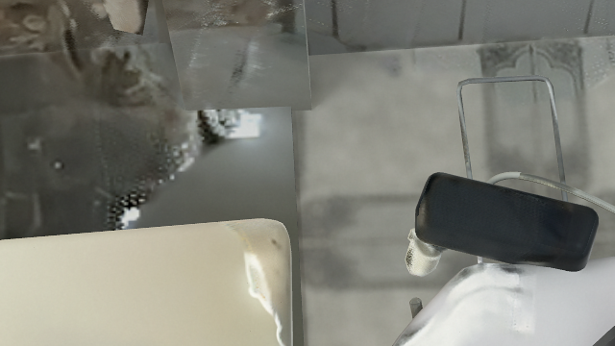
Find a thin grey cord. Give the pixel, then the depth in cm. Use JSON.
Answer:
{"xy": [545, 181], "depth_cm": 120.9}

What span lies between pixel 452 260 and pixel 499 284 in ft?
3.363

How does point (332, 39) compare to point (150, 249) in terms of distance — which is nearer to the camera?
point (150, 249)

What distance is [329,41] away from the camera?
236.1cm

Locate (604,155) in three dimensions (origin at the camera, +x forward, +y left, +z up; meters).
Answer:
(2.298, -0.387, 0.023)

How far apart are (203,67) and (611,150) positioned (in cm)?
54.1

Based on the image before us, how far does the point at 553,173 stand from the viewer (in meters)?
2.289

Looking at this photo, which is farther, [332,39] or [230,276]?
[332,39]

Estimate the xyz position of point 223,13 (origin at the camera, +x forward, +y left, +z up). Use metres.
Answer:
(2.137, 0.102, 0.192)

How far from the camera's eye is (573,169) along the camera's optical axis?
2291 mm

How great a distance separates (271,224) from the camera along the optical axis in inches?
34.58

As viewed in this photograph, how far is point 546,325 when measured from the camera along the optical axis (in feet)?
3.932

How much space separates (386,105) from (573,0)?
280 mm

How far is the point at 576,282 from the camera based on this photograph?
1213 millimetres

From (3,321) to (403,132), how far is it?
4.930ft

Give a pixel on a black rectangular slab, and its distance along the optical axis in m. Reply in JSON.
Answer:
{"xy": [460, 201], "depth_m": 1.214}

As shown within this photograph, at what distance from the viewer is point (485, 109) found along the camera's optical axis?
2.338 m

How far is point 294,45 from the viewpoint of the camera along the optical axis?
86.83 inches

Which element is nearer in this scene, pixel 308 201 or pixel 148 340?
pixel 148 340
